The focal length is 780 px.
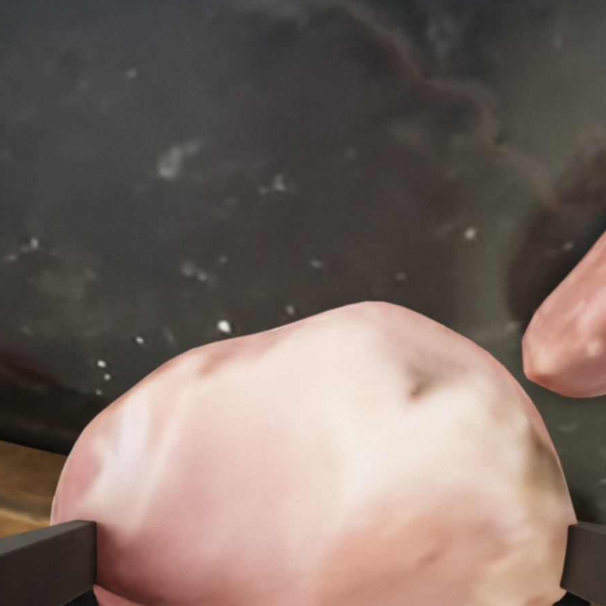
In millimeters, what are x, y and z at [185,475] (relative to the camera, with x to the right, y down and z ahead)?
(-17, 25, 113)

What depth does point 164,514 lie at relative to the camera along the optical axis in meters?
0.115

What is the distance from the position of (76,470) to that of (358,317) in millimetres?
52

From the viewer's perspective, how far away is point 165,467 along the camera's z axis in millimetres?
114

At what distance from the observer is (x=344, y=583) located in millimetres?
111

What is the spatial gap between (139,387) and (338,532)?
3.8 centimetres

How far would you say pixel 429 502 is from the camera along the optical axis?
4.19 inches

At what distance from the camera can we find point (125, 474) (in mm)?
118

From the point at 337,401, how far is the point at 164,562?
37mm

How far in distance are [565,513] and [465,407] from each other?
0.083ft

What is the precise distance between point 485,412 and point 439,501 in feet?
0.045

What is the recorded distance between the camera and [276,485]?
0.108 meters

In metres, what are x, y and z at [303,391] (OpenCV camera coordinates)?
(0.000, 0.012, 0.106)

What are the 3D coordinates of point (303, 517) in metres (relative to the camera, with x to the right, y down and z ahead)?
(0.000, 0.029, 0.108)

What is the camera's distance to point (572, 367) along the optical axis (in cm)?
18.6

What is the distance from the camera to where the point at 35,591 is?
0.096m

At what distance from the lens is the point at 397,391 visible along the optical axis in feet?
0.349
